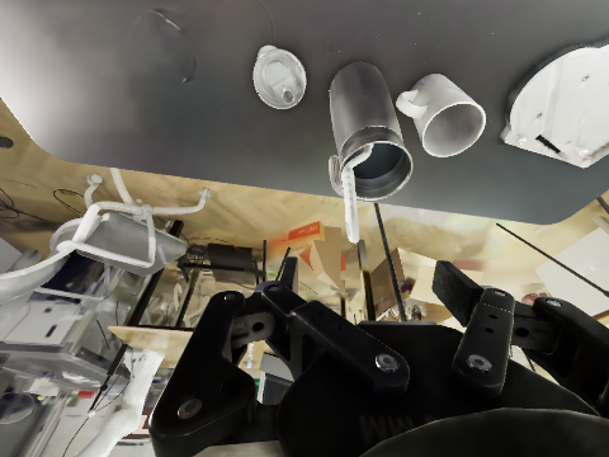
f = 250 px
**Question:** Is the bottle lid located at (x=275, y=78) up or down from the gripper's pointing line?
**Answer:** up

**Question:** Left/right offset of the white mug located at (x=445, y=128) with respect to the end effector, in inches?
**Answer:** 7.5 to the right

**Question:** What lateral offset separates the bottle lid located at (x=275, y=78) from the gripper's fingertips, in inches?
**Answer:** 3.8 to the left

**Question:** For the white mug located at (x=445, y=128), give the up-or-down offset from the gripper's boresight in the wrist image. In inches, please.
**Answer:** 4.4 up

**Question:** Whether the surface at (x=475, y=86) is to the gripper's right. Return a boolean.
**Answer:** True

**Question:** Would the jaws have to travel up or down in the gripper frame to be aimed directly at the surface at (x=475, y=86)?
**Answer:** up

